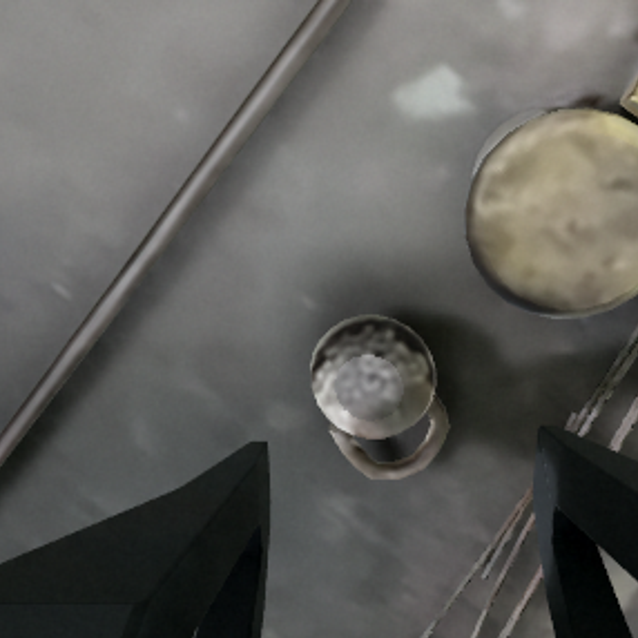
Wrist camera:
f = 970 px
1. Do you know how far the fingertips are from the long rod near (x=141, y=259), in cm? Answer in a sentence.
The distance from the fingertips to the long rod near (x=141, y=259) is 5.6 cm.
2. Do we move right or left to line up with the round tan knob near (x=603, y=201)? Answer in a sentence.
With respect to the fingers, the round tan knob near (x=603, y=201) is located on the right.
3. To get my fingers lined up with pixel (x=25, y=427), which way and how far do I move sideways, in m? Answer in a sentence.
I need to move sideways to line up with pixel (x=25, y=427), and the move is 0.068 m left.
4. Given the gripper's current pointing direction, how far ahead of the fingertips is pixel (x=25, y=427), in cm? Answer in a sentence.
Measured along the approach axis, the fingertips are short of pixel (x=25, y=427) by 2.4 cm.
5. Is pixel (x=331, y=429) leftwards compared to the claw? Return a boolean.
True
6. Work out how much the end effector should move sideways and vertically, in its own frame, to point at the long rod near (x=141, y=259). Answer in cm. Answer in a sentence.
The sideways and vertical offset from the gripper's axis to the long rod near (x=141, y=259) is 4.4 cm left and 2.6 cm up.
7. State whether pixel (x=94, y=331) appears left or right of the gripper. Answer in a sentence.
To reach pixel (x=94, y=331), the hand has to go left.
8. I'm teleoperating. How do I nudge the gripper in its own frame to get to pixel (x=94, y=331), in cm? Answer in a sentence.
In the tool frame, the offset from the fingertips to pixel (x=94, y=331) is 5.3 cm left, 1.3 cm up and 2.4 cm forward.
